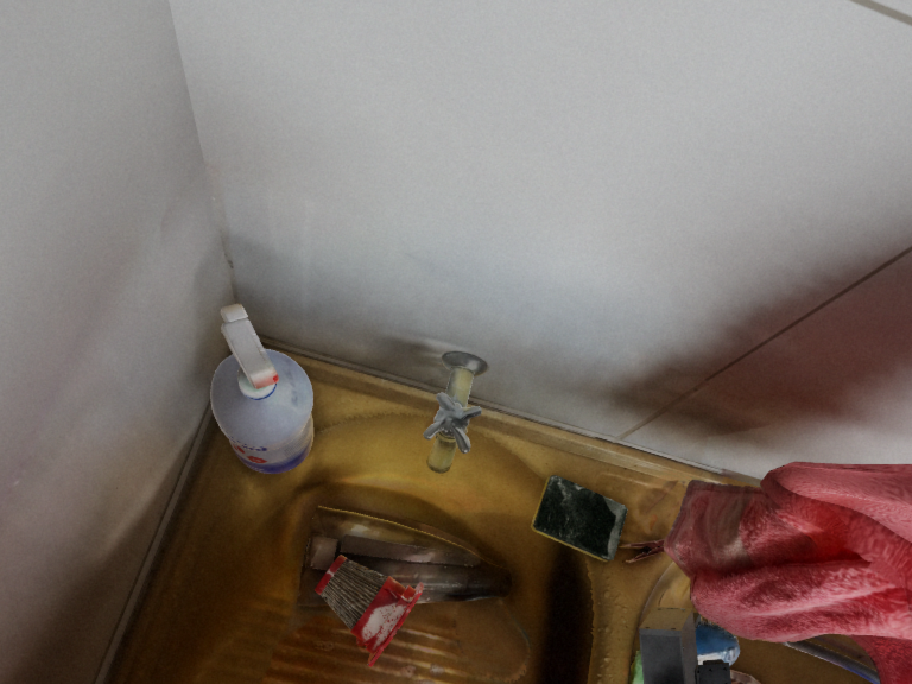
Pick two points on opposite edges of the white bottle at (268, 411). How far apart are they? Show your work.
Physical span ≈ 8.1 cm
Edges: (212, 411), (311, 411)
Span in pixels = 311 - 212 = 99 px
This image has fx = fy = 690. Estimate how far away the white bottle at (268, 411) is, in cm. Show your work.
Distance = focal length · physical span / span in pixels = 690 · 8.1 / 99 = 56.5 cm
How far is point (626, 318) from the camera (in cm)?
56.4
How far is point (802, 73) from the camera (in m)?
0.33
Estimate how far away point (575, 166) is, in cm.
41.4
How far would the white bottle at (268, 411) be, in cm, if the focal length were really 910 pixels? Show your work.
Distance = focal length · physical span / span in pixels = 910 · 8.1 / 99 = 74.5 cm
